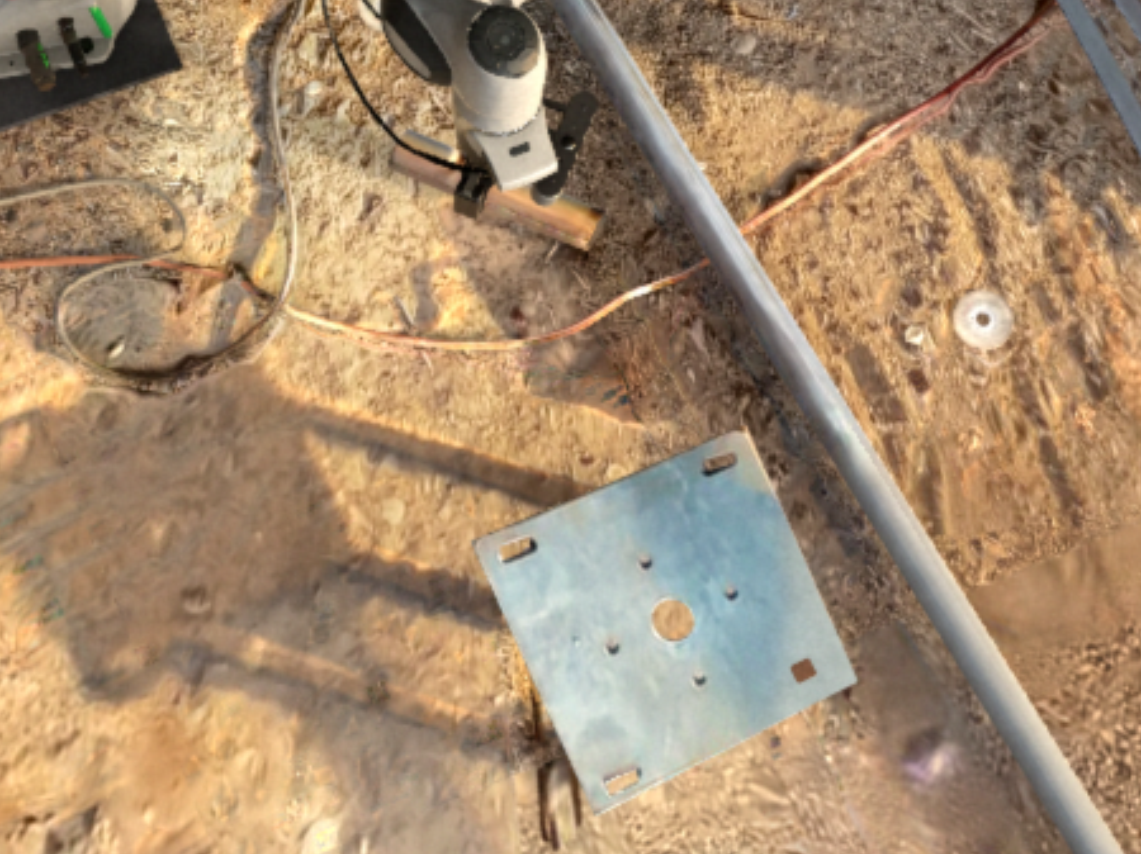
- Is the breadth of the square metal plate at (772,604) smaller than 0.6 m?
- Yes.
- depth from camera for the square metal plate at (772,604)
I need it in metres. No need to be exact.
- 3.0 m.
